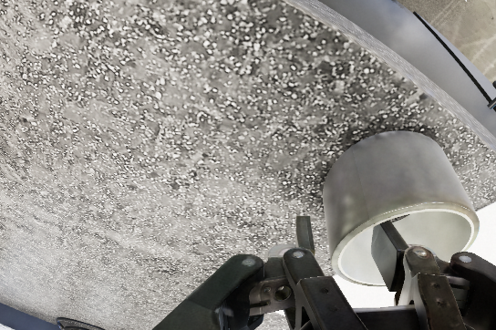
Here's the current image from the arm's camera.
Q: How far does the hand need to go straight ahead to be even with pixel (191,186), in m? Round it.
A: About 0.04 m.
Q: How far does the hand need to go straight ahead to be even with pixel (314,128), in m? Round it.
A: About 0.02 m.
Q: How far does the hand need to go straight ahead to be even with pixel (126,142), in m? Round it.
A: About 0.02 m.
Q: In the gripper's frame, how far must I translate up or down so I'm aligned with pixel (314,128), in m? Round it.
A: It's 0.05 m up in the gripper's frame.
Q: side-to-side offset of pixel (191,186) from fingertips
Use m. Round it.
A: Something like 0.09 m left.
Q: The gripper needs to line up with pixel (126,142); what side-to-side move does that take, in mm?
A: Something like 119 mm left.
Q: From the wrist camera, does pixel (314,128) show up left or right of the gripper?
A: Left!
